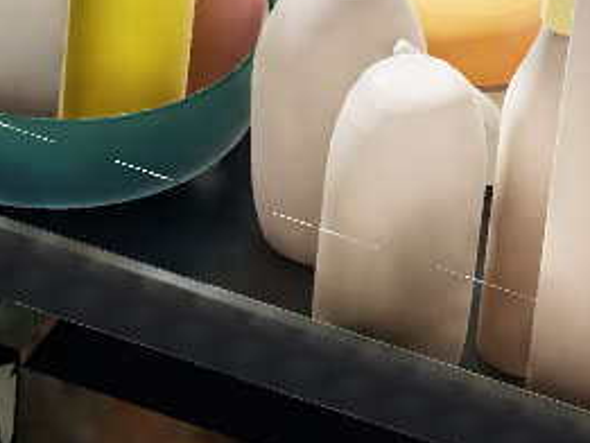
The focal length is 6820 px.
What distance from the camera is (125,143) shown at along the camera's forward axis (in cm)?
393.5

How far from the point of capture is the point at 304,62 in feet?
12.733

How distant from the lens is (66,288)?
12.789 feet

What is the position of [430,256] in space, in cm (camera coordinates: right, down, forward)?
(7.6, 2.0, 381.6)

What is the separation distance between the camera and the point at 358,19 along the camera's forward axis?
12.704ft

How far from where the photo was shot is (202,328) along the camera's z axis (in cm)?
387.2

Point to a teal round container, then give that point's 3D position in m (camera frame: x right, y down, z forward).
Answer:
(89, 163), at (-0.119, -0.033, 3.935)

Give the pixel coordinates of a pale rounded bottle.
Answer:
(419, 188)

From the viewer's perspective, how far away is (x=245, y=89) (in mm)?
3986

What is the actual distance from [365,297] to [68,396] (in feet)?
0.929

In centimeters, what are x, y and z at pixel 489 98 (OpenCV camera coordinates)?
(11.4, -7.2, 399.0)

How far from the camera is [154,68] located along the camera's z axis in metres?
3.961

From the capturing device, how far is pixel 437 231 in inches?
149.88
